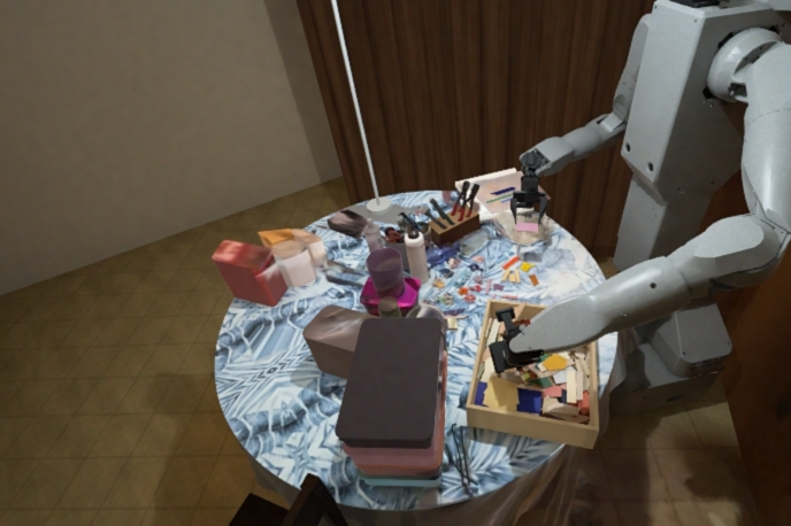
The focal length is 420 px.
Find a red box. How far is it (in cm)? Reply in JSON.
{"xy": [263, 275], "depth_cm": 127.0}
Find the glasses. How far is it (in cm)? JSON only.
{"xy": [461, 434], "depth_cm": 97.1}
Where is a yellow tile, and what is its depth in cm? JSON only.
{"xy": [505, 389], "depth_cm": 99.7}
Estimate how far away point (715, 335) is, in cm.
158.9
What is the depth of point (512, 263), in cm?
140.3
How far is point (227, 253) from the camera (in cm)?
129.8
